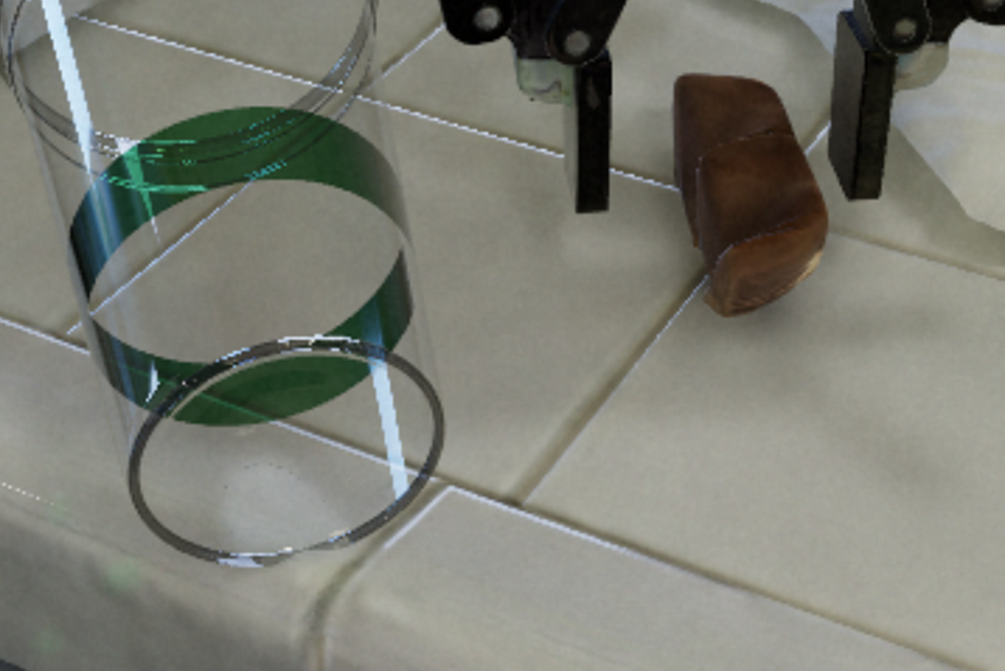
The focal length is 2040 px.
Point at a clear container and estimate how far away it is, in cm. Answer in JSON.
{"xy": [242, 65], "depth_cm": 38.8}
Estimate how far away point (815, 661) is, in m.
0.351
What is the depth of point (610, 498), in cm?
38.7
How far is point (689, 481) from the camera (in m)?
0.392
